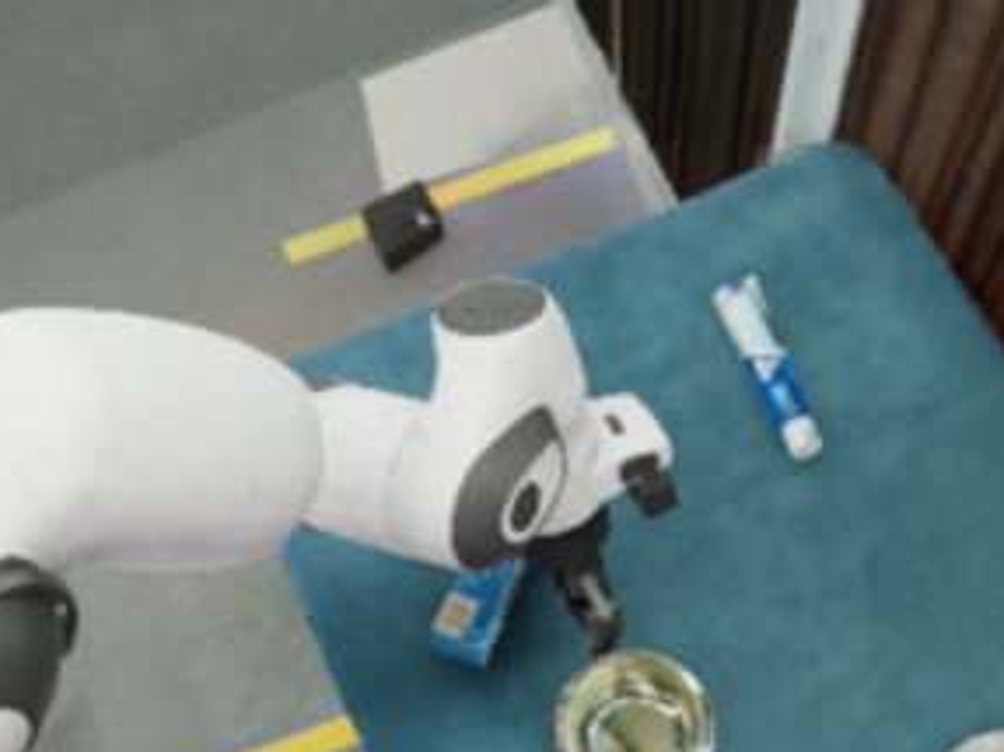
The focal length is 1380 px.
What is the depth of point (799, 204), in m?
1.351
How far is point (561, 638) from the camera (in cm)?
118.5
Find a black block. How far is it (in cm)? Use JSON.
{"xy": [411, 211], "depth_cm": 217.2}
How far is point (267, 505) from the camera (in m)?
0.607
